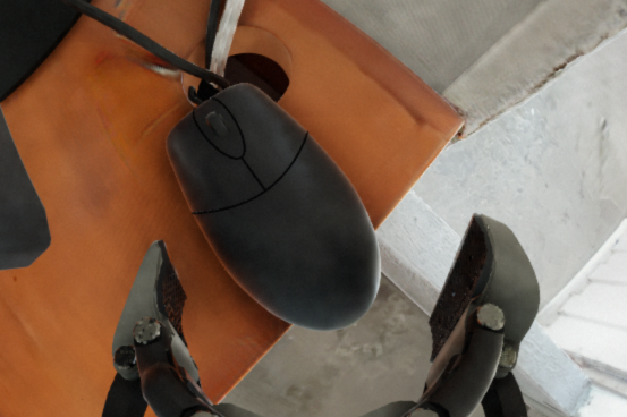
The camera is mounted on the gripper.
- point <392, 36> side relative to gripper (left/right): Right.
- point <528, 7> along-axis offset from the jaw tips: 14 mm.
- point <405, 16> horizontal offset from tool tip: 42 mm right.
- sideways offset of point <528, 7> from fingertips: 73 mm right.
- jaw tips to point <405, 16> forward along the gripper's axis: 62 mm.
